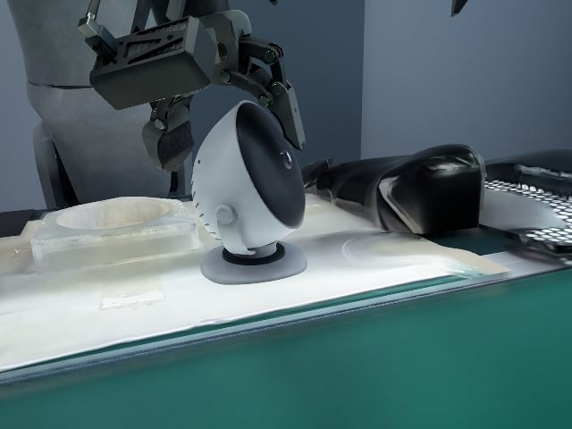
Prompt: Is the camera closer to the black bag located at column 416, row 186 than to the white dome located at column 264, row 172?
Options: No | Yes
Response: No

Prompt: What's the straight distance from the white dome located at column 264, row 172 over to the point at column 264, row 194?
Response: 1.6 cm

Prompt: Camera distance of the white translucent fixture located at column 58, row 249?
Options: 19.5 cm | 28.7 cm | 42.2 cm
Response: 42.2 cm

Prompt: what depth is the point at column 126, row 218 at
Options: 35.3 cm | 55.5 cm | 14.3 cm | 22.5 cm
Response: 55.5 cm

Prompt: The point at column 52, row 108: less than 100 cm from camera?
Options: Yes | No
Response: Yes

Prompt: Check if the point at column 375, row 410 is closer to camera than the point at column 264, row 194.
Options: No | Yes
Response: Yes

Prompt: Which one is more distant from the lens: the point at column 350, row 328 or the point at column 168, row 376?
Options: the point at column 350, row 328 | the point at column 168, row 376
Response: the point at column 350, row 328

